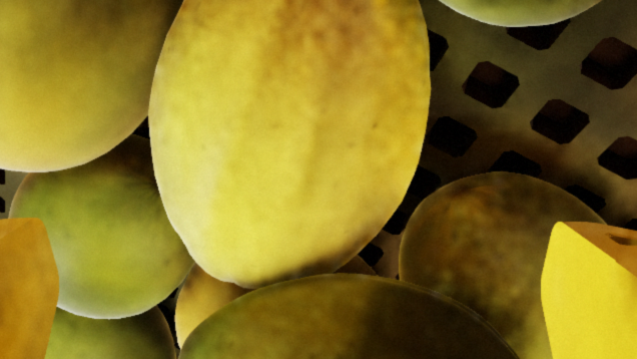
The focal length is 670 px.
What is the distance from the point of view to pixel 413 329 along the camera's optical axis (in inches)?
5.02

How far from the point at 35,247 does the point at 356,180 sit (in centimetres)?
5.8

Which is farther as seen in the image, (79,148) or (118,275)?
(118,275)

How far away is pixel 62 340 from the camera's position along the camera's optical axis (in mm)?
235

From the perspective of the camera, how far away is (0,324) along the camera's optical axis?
0.283 ft

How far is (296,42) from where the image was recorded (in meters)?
0.112

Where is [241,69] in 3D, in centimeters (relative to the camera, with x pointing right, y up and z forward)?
(-1.3, 1.8, 11.3)

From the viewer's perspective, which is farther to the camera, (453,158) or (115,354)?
(115,354)

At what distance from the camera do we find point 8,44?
126 millimetres

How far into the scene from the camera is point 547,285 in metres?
0.103

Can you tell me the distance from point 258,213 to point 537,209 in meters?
0.064

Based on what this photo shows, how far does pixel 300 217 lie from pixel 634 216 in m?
0.093

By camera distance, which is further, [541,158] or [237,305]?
[541,158]

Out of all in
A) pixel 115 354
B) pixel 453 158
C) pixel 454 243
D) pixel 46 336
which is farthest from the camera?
pixel 115 354

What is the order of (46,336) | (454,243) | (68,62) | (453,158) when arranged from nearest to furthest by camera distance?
1. (46,336)
2. (68,62)
3. (454,243)
4. (453,158)

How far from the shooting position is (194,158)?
12.5 centimetres

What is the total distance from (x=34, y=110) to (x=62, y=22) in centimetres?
2.3

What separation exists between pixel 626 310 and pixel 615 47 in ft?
0.308

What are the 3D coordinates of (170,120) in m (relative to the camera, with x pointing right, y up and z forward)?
(-0.028, 0.011, 0.128)

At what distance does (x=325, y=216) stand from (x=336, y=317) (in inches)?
0.78

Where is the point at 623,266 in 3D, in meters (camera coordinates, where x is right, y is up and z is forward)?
(0.035, -0.010, 0.076)

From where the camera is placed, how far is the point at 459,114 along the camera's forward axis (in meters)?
0.167

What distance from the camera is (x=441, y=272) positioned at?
0.509ft
